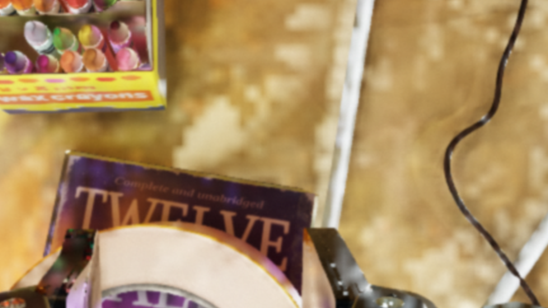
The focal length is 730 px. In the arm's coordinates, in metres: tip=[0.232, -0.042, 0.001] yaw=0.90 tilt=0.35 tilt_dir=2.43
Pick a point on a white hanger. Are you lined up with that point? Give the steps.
White hanger: at (341, 141)
Where the gripper would land: (202, 254)
Error right in the image ≈ 0.062 m
Error up in the image ≈ 0.046 m
Image right, in the arm's axes = (cos(yaw), sin(yaw)) = (cos(0.90), sin(0.90)) = (0.622, 0.783)
Image up, in the arm's axes = (-sin(yaw), cos(yaw)) = (-0.783, 0.622)
Move = error right * image right + error up * image up = 0.062 * (0.622, 0.783) + 0.046 * (-0.783, 0.622) = (0.003, 0.077) m
Goal = tip + move = (0.232, -0.042) + (0.003, 0.077) = (0.235, 0.035) m
Distance to move = sqrt(0.003^2 + 0.077^2) = 0.077 m
Lined up (within 0.02 m)? 0.077 >= 0.02, so no
